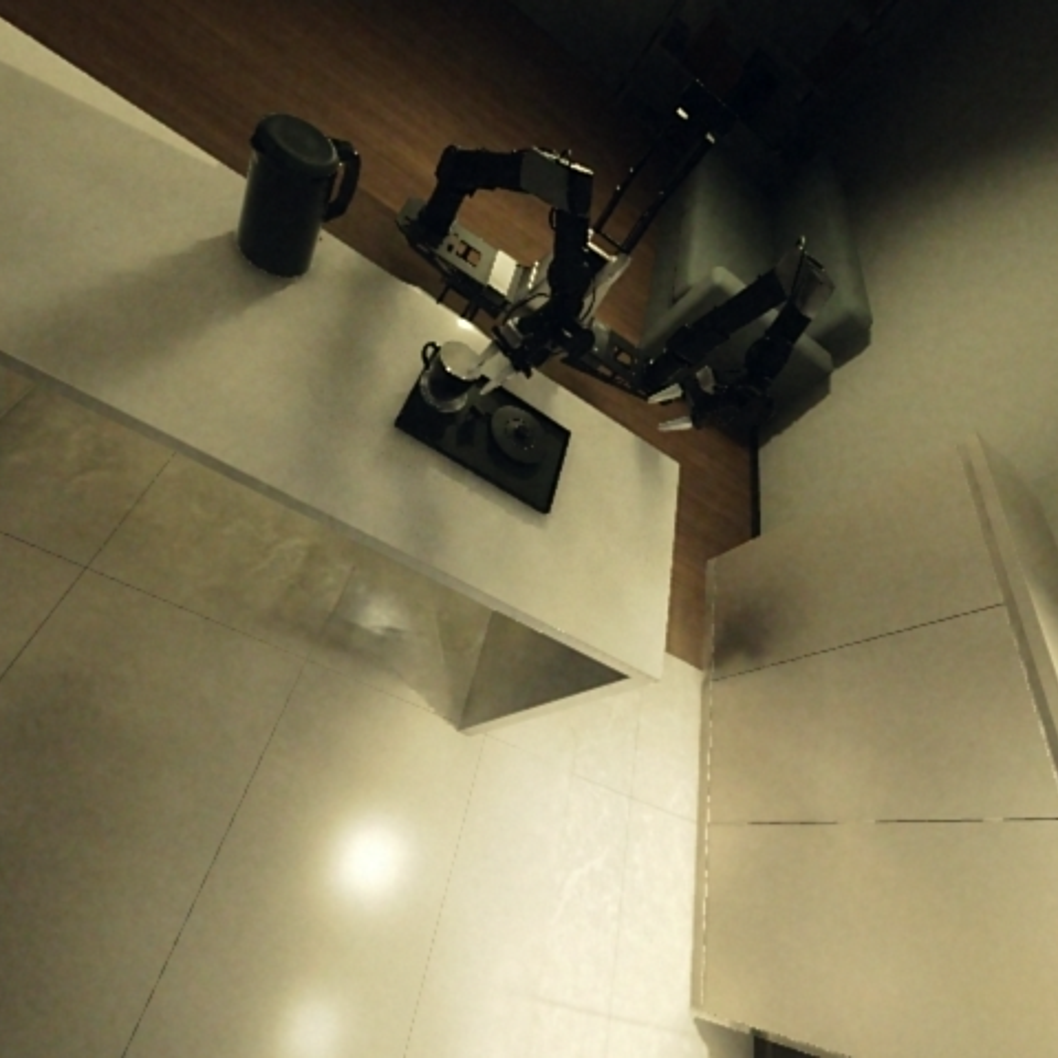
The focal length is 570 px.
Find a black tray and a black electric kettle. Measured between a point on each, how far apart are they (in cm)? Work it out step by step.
Black tray: at (538, 494), depth ≈ 118.7 cm
Black electric kettle: at (276, 239), depth ≈ 101.6 cm
Offset in the image plane ≈ 65.0 cm
Depth offset = 118.7 - 101.6 = 17.1 cm
Total distance = sqrt(offset in the image plane^2 + depth offset^2) = sqrt(65.0^2 + 17.1^2) = 67.2 cm
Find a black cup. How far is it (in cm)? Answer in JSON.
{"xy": [455, 358], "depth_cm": 114.4}
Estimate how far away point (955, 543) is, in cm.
176.5
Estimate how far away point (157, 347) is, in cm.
91.0
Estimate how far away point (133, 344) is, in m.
0.892
